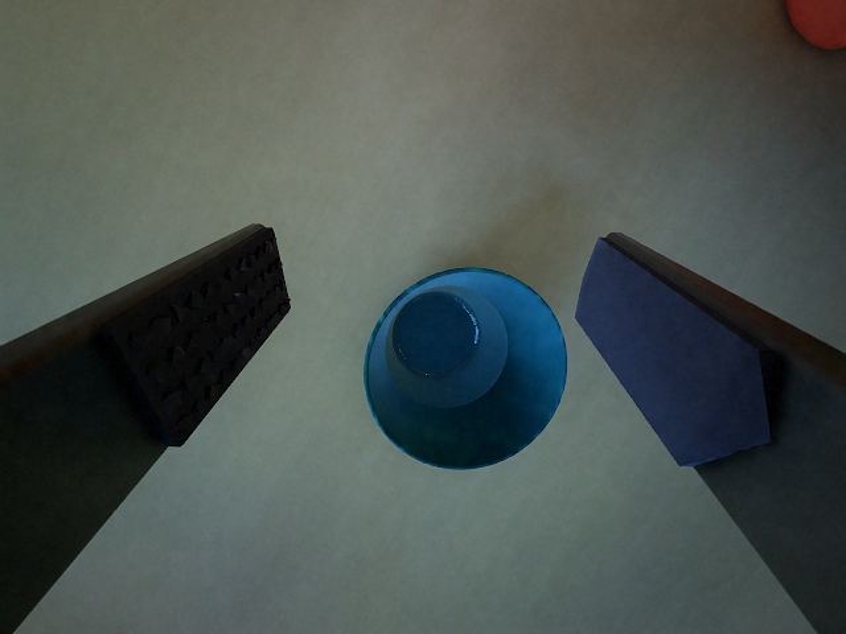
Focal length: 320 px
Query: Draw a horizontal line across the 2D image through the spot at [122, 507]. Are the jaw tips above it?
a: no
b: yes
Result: b
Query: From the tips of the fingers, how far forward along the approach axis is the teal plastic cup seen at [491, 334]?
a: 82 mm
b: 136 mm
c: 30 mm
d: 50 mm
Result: d
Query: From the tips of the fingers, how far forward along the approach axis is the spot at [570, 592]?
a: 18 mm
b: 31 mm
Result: a
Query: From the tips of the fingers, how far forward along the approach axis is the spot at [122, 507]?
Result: 13 mm
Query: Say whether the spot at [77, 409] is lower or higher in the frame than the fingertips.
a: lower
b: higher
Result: a
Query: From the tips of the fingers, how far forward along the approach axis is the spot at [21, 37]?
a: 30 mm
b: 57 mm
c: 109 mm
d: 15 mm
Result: c
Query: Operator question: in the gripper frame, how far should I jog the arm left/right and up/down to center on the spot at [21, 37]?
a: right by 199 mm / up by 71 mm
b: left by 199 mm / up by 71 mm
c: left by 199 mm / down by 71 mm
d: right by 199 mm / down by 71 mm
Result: b
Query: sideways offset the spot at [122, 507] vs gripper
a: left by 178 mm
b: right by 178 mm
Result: a
